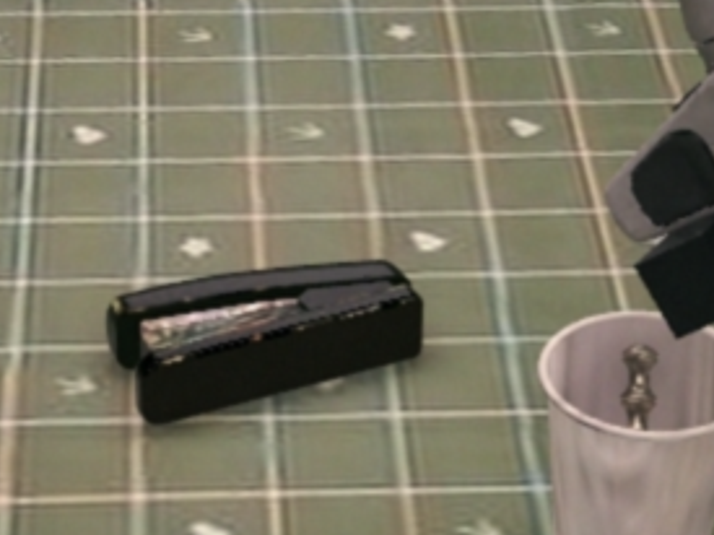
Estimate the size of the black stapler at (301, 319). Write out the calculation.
Real span ≈ 11.9 cm
Endpoints: (119, 365), (415, 291)
Apparent span = √((415 - 119)² + (365 - 291)²) = 305 px
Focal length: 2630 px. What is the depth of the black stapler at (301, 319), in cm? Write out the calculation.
Distance = focal length × real span / apparent span = 2630 × 11.9 / 305 = 102.6 cm
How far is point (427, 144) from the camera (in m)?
1.174
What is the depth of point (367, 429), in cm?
100.1
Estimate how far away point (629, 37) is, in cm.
125.6
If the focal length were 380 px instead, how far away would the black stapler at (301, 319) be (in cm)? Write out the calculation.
Distance = focal length × real span / apparent span = 380 × 11.9 / 305 = 14.8 cm
